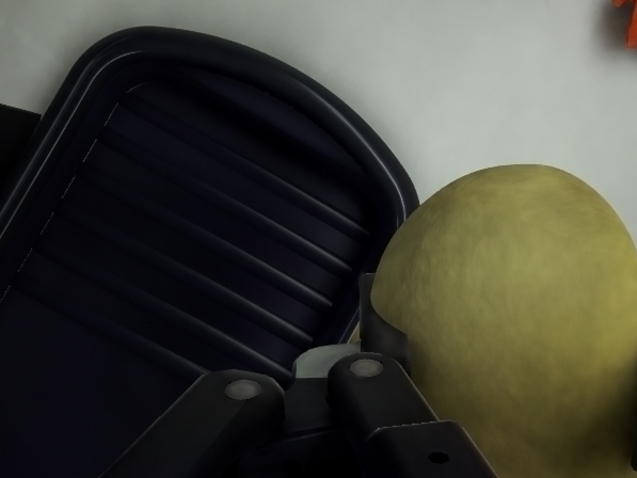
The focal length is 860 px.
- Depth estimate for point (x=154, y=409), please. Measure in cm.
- Depth: 36.0 centimeters.
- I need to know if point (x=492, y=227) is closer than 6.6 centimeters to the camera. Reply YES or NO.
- NO
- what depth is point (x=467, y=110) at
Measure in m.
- Close to 0.382 meters.
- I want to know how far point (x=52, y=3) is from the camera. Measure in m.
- Roughly 0.362 meters from the viewpoint.
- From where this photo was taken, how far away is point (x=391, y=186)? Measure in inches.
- The camera is 13.6 inches from point (x=391, y=186).
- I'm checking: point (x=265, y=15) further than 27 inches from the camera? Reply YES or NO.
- NO
